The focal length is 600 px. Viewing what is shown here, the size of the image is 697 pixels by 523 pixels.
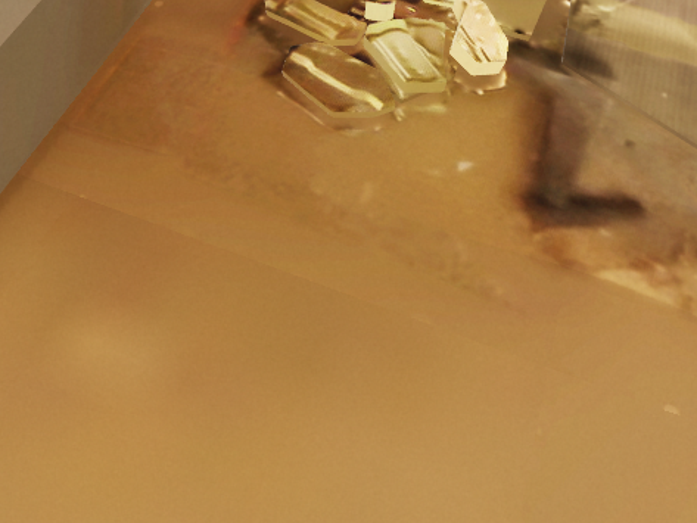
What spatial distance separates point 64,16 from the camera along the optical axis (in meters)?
0.333

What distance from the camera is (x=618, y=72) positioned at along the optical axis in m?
0.433

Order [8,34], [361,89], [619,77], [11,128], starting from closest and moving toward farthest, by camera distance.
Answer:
[8,34]
[11,128]
[361,89]
[619,77]

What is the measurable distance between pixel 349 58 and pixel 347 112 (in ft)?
0.147

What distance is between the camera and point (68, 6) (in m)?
0.334

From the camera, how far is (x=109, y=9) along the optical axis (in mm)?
370

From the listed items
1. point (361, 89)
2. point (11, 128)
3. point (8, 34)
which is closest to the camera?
point (8, 34)

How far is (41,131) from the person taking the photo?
34.4 centimetres

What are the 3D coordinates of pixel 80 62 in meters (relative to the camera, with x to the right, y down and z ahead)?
(-0.161, -0.119, 0.358)

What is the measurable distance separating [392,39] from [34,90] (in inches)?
8.98

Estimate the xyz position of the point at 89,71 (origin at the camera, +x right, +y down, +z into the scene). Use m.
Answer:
(-0.160, -0.117, 0.369)

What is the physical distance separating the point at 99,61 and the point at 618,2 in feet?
1.288

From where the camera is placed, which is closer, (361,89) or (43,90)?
(43,90)

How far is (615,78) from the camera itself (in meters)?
0.429

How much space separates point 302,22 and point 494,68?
0.455ft

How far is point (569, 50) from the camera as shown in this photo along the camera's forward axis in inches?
17.34

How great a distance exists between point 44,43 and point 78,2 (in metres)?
0.035

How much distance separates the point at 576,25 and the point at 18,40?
380 mm

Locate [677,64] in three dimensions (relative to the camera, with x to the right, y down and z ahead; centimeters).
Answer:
(24.3, -14.6, 44.4)

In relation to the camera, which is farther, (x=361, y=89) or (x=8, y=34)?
(x=361, y=89)

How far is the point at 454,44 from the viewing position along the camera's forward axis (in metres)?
0.417

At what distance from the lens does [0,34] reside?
11.78 inches

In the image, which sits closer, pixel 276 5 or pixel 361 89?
pixel 361 89
